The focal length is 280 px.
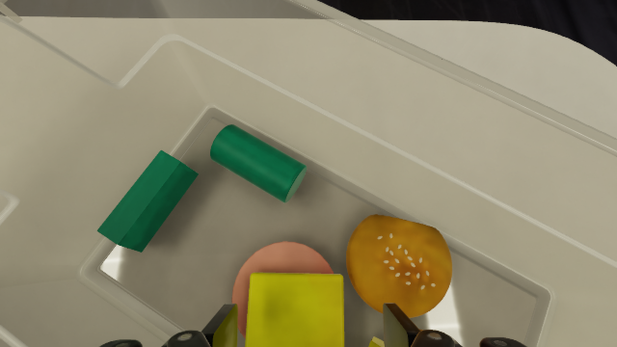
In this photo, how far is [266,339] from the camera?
156mm

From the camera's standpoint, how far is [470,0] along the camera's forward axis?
123.6 centimetres

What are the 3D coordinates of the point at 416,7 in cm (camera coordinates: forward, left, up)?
(122.2, -47.4, 72.6)

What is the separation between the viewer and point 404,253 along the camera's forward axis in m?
0.171

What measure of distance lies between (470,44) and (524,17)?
1.367m

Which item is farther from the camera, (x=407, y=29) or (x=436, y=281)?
(x=407, y=29)

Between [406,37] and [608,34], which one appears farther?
[608,34]

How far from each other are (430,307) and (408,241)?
0.041 metres

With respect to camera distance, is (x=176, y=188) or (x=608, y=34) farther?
(x=608, y=34)

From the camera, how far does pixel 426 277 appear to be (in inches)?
6.60

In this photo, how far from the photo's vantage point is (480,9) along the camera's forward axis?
122.2 cm

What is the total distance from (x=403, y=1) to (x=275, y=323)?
143.1 centimetres

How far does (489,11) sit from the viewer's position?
4.001 feet

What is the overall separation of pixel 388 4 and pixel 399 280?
136.2 cm

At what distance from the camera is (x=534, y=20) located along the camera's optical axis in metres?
1.206

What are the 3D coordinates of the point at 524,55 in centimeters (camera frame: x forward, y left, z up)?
(24.4, -18.9, 10.3)

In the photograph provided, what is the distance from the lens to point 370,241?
17.6 centimetres
